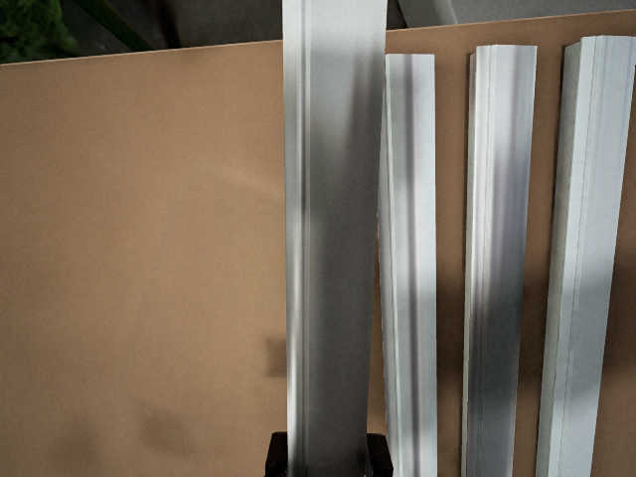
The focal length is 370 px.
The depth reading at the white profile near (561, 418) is 8.2 inches.
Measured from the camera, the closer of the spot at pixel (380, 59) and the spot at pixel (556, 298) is the spot at pixel (380, 59).
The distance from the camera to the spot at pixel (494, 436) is 8.5 inches.
